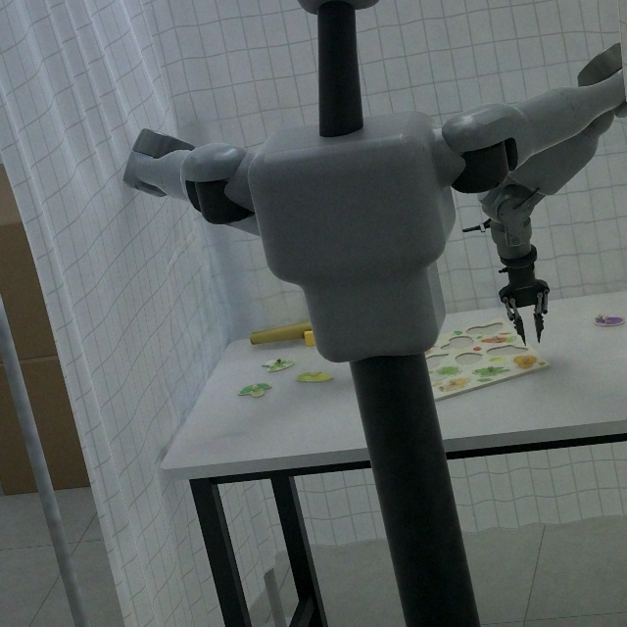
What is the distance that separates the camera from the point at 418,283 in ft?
12.642

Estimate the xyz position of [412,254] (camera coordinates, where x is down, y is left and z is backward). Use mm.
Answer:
(-96, -161, -3798)

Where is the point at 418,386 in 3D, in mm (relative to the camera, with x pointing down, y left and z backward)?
(123, -177, -3954)

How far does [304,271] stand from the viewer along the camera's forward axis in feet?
12.626

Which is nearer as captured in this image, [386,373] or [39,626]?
[386,373]

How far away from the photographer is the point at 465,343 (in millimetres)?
4563

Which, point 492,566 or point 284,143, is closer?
point 284,143

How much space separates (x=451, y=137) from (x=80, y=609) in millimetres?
1022

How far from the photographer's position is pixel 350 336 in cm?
390.2

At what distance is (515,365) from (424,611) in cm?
55.5

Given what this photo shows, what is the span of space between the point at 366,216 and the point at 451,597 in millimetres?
729

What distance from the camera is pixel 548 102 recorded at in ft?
12.711

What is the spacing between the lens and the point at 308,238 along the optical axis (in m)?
3.822

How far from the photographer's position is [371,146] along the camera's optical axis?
12.332ft

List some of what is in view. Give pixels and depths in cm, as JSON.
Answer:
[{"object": "wooden vegetable puzzle board", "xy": [458, 342], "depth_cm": 457.6}]

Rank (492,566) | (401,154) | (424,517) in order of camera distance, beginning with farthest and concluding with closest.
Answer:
(492,566), (424,517), (401,154)

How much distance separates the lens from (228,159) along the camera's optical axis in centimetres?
387.9

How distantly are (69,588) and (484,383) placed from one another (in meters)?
0.888
